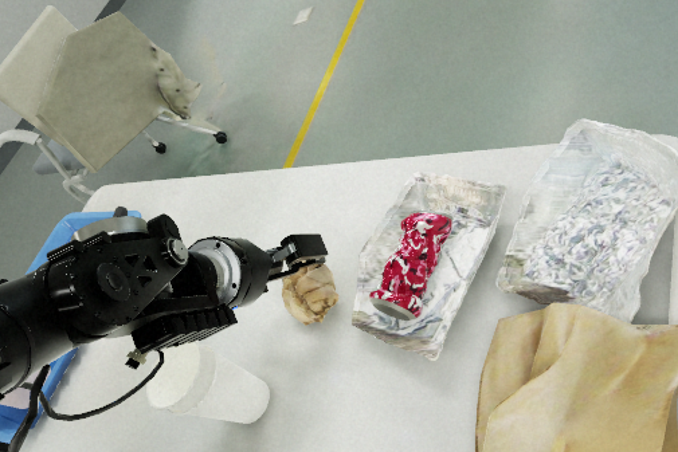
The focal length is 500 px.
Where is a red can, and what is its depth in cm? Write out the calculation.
Pixel: (403, 272)
Edges: (391, 316), (429, 210)
Size in the image = √((429 − 391)² + (316 − 210)²) = 113 px
Real size ≈ 12.9 cm
Depth = focal length × real size ÷ size in the image = 500 × 12.9 ÷ 113 = 57.1 cm
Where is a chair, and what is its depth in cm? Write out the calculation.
Pixel: (86, 121)
Edges: (57, 172), (158, 47)
Size in the image = √((158 − 57)² + (172 − 47)²) = 161 px
Real size ≈ 68.2 cm
Depth = focal length × real size ÷ size in the image = 500 × 68.2 ÷ 161 = 211.8 cm
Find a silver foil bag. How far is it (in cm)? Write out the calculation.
Pixel: (586, 196)
Edges: (526, 190), (655, 248)
Size in the image = √((655 − 526)² + (248 − 190)²) = 141 px
Real size ≈ 14.7 cm
Depth = focal length × real size ÷ size in the image = 500 × 14.7 ÷ 141 = 52.1 cm
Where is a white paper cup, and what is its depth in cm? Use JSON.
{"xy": [238, 400], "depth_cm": 57.5}
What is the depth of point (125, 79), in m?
2.072
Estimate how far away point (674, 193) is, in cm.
47.8
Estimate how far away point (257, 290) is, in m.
0.511
